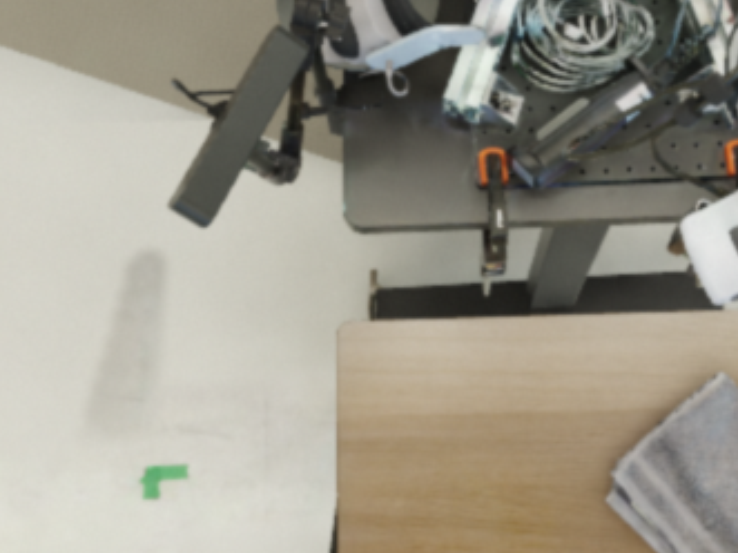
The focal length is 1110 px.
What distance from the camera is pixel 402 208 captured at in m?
1.175

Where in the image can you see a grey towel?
[710, 516]

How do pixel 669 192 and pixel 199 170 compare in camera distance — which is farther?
pixel 669 192

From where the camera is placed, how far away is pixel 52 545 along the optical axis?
6.128 ft

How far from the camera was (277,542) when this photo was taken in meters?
1.849

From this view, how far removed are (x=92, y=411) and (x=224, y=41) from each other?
0.724 m

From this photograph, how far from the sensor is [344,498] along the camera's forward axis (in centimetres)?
116.4

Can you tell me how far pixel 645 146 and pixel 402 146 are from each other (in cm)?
26.2

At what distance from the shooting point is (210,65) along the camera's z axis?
210.0 centimetres

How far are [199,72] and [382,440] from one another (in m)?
1.123

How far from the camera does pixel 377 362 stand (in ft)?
3.944

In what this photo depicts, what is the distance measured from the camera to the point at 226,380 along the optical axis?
1.931 metres

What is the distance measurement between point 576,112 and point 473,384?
0.310m

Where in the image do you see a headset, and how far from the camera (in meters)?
[384, 36], 1.103 meters

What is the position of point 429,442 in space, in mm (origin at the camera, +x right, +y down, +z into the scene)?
(66, 175, 1175)

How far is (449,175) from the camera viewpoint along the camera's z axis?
1.183 m

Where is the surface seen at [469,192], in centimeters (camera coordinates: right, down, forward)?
(10.9, -9.0, 117.6)
